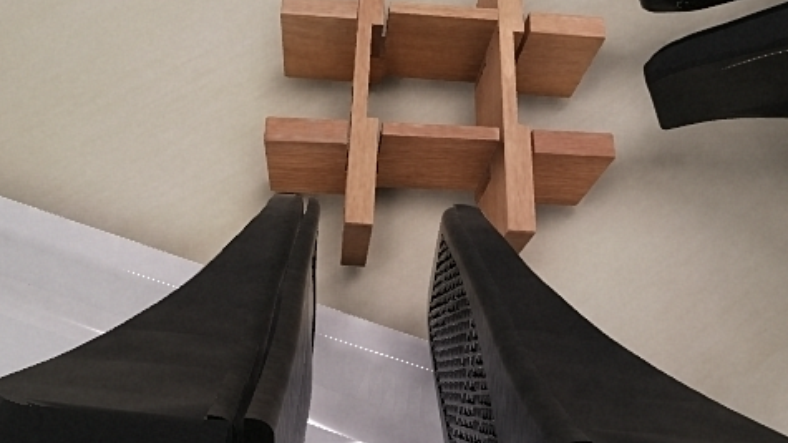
the notched wooden stick at (355, 183) along-axis offset from the fingertips = 2.3 cm
remaining stroke from the gripper tips to the spot at (750, 272) = 3.5 cm
the notched wooden stick at (355, 183) lateral displacement from the gripper axis = 0.3 cm left
